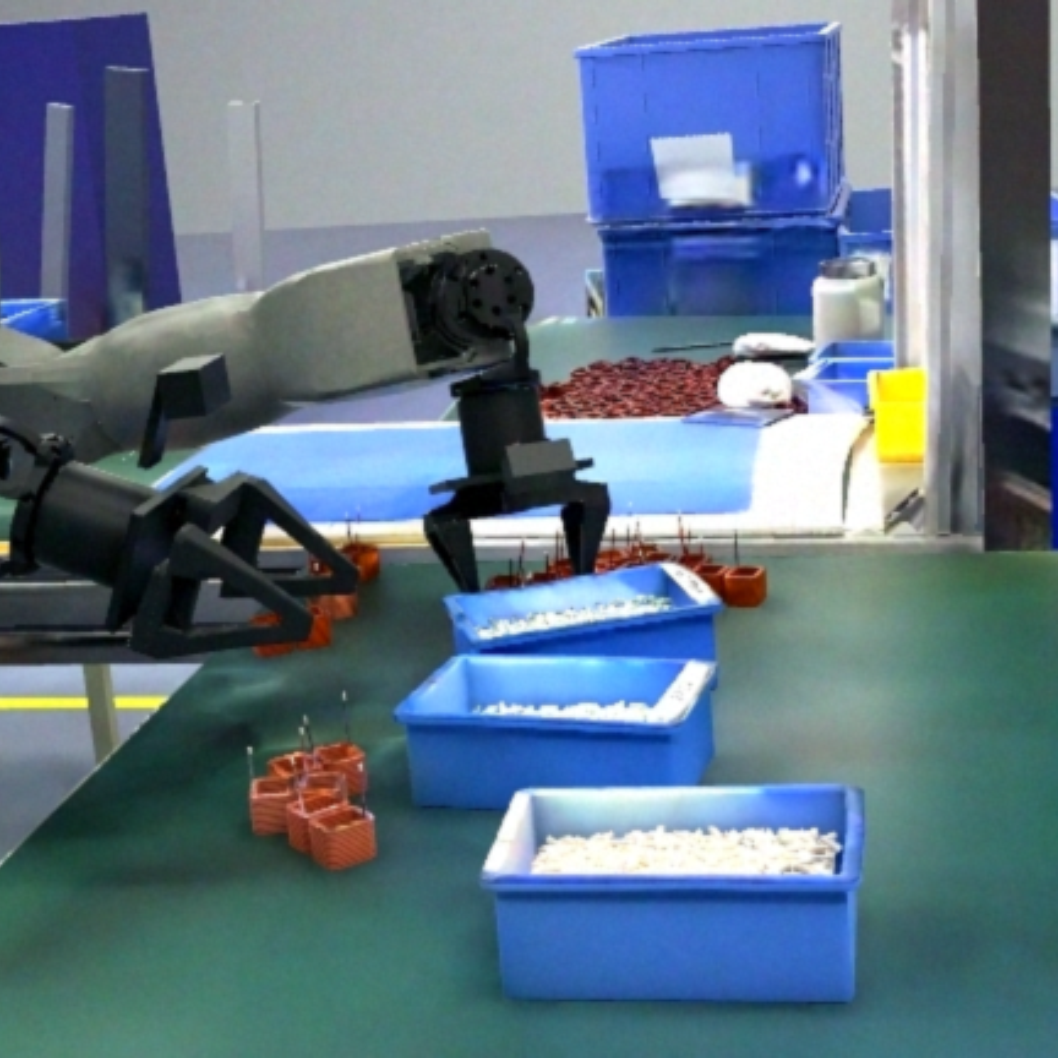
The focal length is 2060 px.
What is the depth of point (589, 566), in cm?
139.9
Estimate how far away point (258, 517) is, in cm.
111.5
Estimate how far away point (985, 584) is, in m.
1.483
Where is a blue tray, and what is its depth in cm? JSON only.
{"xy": [733, 914], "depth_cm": 90.0}
